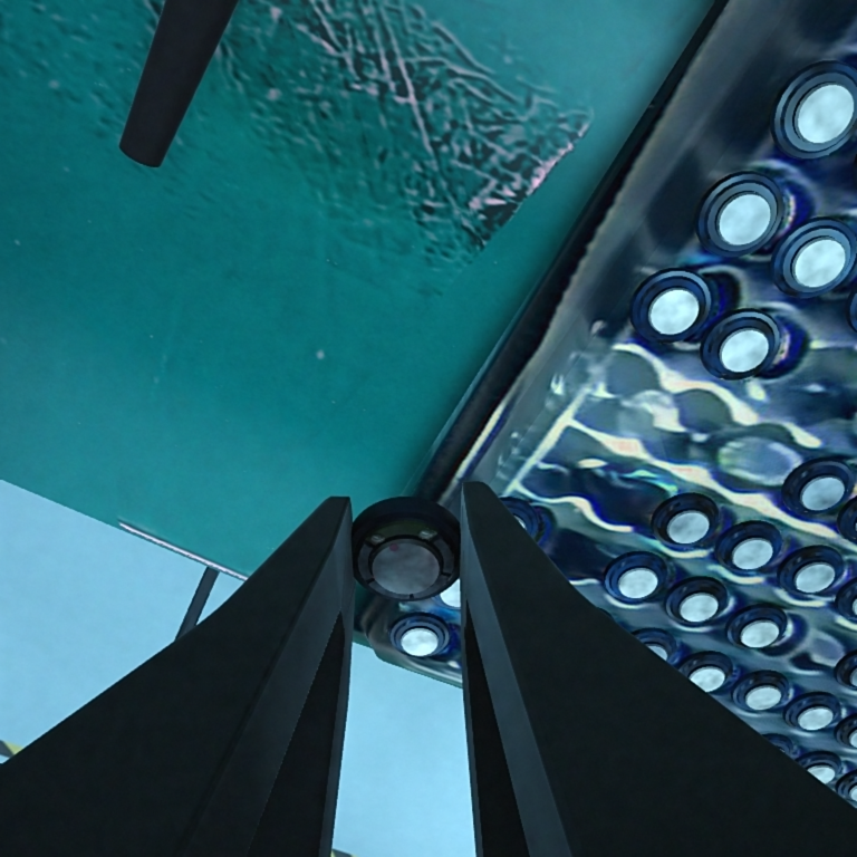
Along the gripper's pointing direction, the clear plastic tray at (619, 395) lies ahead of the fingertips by 6.2cm.
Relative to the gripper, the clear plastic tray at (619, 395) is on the right.
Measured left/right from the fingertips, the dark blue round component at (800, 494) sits 8.8cm to the right.
